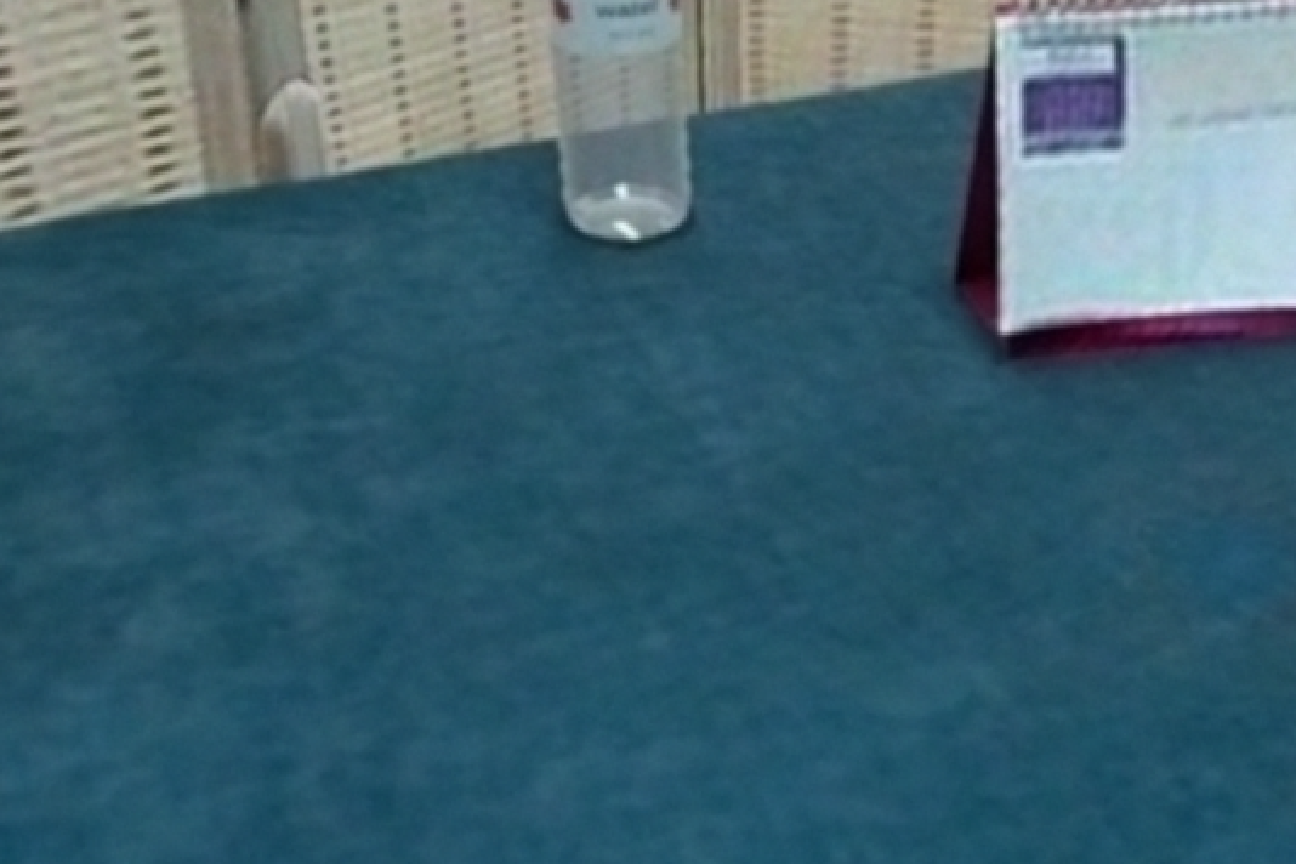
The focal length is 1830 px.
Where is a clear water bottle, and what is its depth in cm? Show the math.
Pixel: (644, 66)
Endpoints: (548, 37), (681, 29)
Span in the image = √((681 − 548)² + (37 − 29)²) = 133 px
Real span ≈ 6.3 cm
Depth = focal length × real span / span in the image = 1830 × 6.3 / 133 = 86.7 cm
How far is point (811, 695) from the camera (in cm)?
64.1
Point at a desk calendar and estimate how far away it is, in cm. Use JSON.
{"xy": [1107, 202], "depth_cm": 81.2}
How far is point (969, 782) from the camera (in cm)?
60.7
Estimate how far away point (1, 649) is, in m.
0.652
